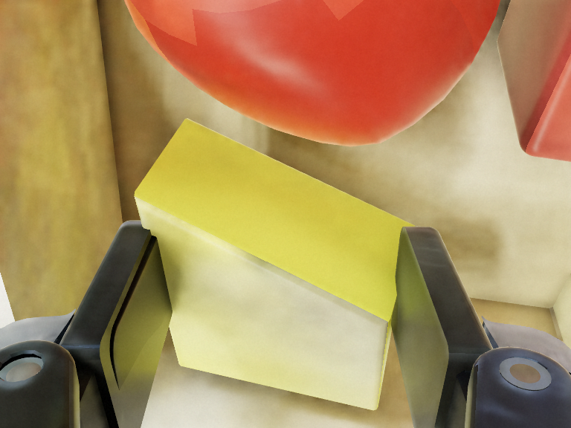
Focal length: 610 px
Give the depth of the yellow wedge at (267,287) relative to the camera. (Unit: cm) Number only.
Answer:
11.0
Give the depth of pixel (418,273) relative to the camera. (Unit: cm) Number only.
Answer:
9.8
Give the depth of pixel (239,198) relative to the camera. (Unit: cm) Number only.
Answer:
11.3
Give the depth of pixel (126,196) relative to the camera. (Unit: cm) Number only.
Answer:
16.6
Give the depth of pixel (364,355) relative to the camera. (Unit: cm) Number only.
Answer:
11.8
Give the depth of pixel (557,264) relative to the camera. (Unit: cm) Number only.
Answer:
16.4
